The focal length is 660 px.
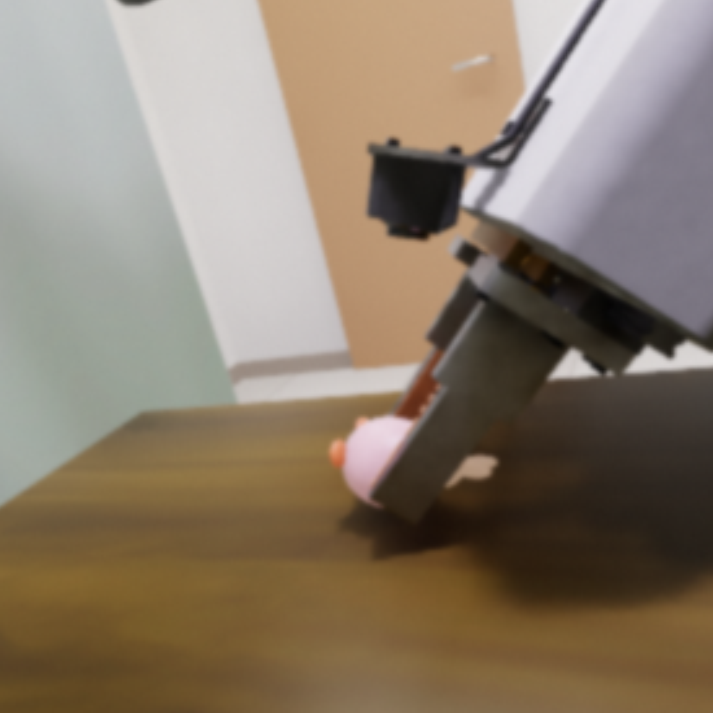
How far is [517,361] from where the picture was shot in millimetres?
165

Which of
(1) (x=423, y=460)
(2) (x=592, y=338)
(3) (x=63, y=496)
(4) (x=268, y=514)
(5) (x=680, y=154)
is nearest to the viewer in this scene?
(5) (x=680, y=154)

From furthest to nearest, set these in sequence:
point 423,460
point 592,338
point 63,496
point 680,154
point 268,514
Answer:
point 63,496
point 268,514
point 423,460
point 592,338
point 680,154

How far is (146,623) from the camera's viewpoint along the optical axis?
0.187 meters

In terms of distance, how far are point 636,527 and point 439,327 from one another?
0.081 meters

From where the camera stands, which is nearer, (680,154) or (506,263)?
(680,154)

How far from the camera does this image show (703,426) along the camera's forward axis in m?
0.216

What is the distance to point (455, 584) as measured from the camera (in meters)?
0.170

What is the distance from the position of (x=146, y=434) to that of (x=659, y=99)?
0.297 metres

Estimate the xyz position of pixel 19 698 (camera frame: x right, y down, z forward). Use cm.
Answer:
(-8.9, 9.1, 16.9)

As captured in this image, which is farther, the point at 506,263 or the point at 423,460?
the point at 423,460

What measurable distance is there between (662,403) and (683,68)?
0.511ft

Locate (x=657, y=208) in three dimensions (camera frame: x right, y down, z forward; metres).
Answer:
(0.051, -0.025, 0.114)

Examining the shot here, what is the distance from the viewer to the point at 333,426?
0.293m

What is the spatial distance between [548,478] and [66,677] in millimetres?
152

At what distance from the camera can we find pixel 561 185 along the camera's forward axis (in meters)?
0.117

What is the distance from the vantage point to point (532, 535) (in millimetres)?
183

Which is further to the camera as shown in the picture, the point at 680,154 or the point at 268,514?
the point at 268,514

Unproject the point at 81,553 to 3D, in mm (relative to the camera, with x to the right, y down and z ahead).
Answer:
(-100, 73, 237)

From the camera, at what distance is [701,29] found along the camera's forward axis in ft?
0.353

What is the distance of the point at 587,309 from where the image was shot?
0.142 metres

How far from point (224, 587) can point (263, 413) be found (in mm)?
143
